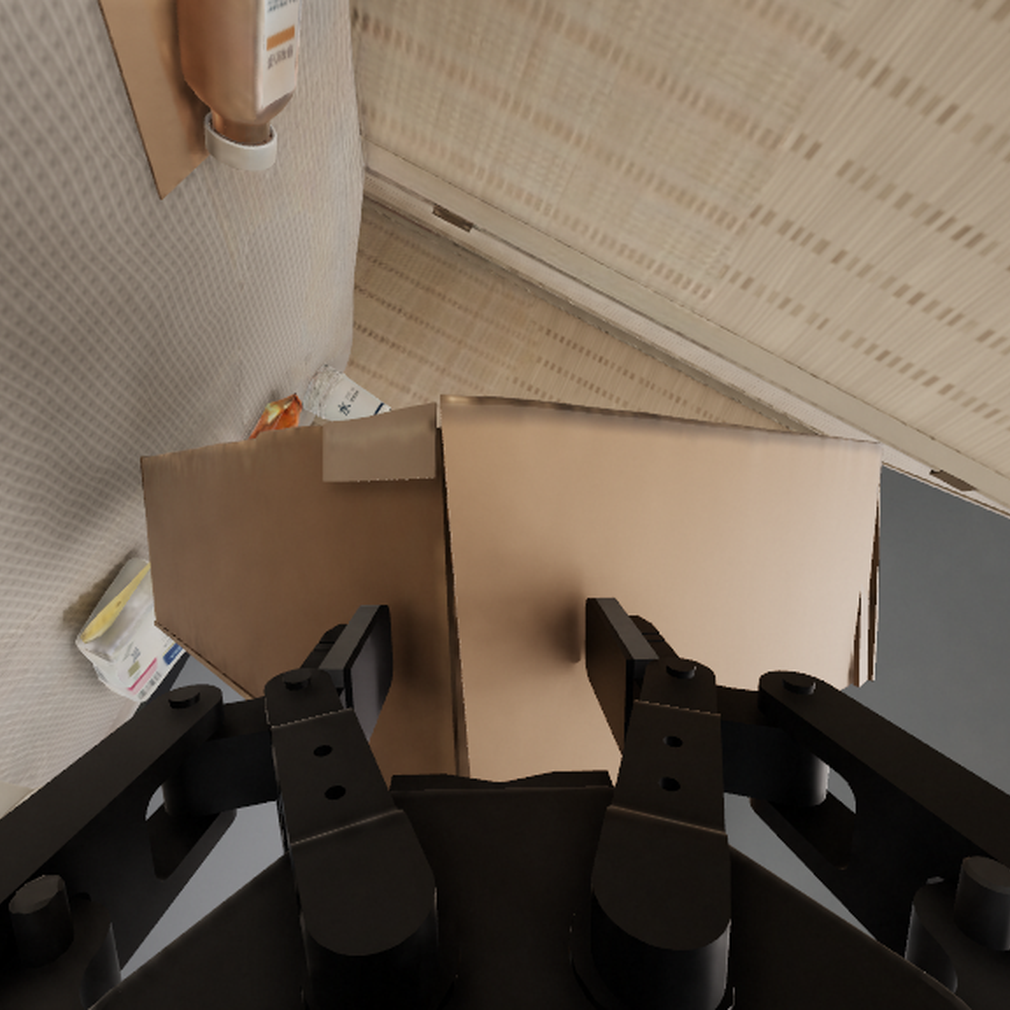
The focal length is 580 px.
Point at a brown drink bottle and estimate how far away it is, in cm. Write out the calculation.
Location: (260, 60)
Edge pixels: (182, 72), (295, 72)
Size in pixels = 295 - 182 = 113 px
Physical size ≈ 6.0 cm
Distance = focal length × physical size / size in pixels = 580 × 6.0 / 113 = 30.8 cm
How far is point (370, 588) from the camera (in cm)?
16.1
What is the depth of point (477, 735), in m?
0.134
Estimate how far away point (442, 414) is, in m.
0.119
